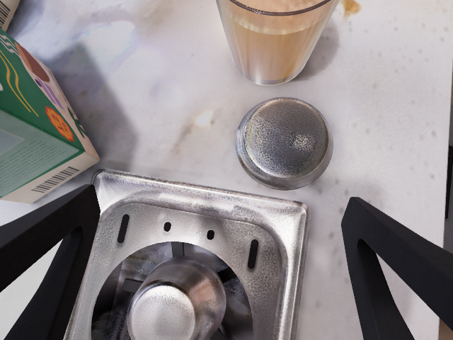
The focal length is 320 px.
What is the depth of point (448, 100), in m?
0.236
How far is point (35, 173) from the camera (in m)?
0.207
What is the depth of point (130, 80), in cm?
25.7
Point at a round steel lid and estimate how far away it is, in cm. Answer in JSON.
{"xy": [277, 156], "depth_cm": 22.2}
